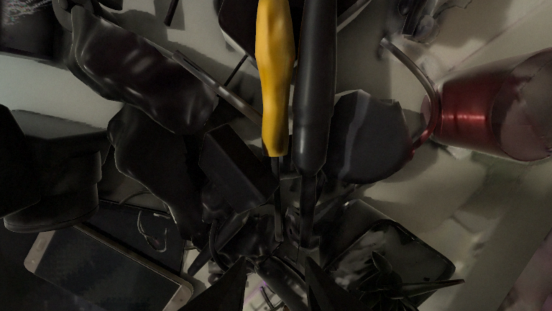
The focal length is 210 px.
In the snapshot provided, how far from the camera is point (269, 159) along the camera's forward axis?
0.164 meters

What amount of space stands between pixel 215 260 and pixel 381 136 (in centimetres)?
15.9

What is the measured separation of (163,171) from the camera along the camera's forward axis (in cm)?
14.7

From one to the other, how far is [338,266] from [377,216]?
0.045 meters

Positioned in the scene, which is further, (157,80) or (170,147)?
(170,147)

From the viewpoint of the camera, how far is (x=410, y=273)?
0.146 m

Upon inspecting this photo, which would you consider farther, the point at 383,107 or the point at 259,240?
the point at 259,240

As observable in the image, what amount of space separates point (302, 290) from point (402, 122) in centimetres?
15.6

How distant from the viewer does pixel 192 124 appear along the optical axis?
143mm

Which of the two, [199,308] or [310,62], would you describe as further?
[310,62]

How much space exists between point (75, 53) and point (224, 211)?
0.139m

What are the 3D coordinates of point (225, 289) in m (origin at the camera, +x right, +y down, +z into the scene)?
(-0.020, 0.054, 0.084)

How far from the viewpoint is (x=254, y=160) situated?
0.141 metres

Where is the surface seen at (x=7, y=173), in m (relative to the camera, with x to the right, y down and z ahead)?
(-0.149, 0.010, 0.116)

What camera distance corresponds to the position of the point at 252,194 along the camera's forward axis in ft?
0.429

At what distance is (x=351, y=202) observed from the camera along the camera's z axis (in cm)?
17.8

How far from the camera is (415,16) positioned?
14.9cm
